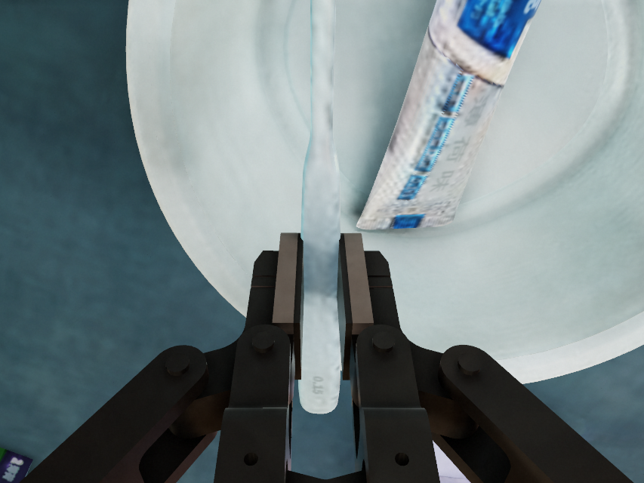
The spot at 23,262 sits 0.316 metres from the camera.
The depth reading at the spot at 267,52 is 0.262 metres.
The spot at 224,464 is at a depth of 0.094 metres.
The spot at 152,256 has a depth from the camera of 0.316 metres.
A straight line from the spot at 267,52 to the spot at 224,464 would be 0.212 metres long.
